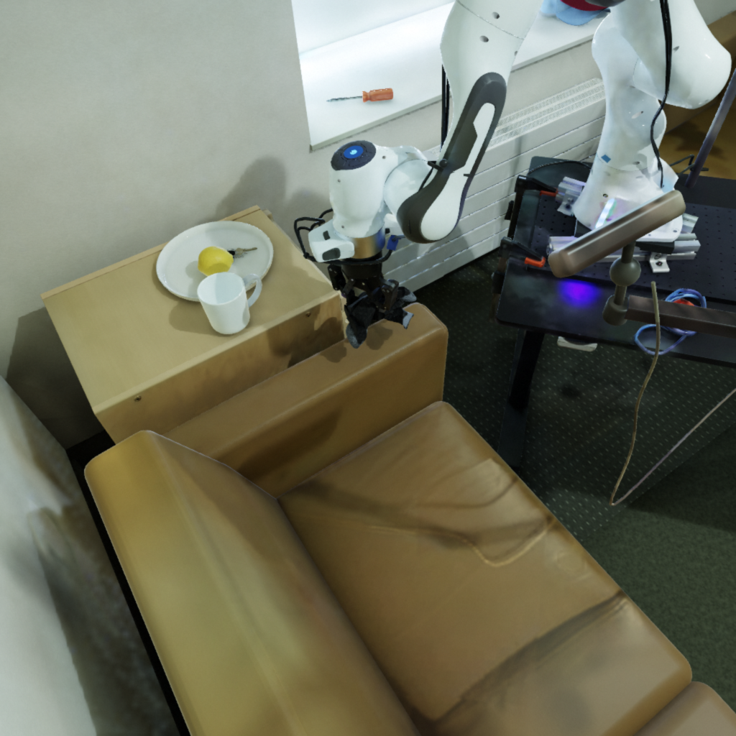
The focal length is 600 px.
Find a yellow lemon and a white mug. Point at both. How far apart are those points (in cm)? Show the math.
Yellow lemon: pixel (223, 260), depth ≈ 129.7 cm
White mug: pixel (220, 295), depth ≈ 124.1 cm
Difference across the image ≈ 8.2 cm
Depth difference = 129.7 - 124.1 = 5.6 cm
Straight-line distance = √(difference across the image² + depth difference²) = √(8.2² + 5.6²) = 9.9 cm
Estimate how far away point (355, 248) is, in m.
1.005
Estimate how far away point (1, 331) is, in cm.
144.2
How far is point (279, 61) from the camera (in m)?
1.402
